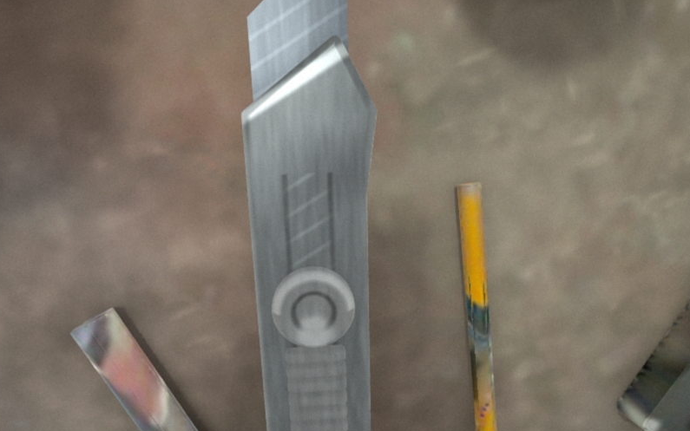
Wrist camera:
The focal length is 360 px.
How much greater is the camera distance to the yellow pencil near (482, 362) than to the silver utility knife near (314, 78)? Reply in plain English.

Measured from the camera, the yellow pencil near (482, 362) sits behind the silver utility knife near (314, 78) by 0.074 metres.

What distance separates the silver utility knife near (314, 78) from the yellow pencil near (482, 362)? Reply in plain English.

The distance separating the silver utility knife near (314, 78) and the yellow pencil near (482, 362) is roughly 0.119 metres.

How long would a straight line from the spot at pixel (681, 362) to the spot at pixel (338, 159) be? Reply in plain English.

The distance from the spot at pixel (681, 362) to the spot at pixel (338, 159) is 0.160 metres.

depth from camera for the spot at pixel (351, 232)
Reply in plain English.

From the viewpoint of this photo, the spot at pixel (351, 232) is 0.064 metres away.

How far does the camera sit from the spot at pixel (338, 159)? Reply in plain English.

Along the camera's viewing axis, the spot at pixel (338, 159) is 0.062 metres out.

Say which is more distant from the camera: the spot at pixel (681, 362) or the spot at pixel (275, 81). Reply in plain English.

Seen from the camera, of the spot at pixel (681, 362) and the spot at pixel (275, 81) the further one is the spot at pixel (681, 362).

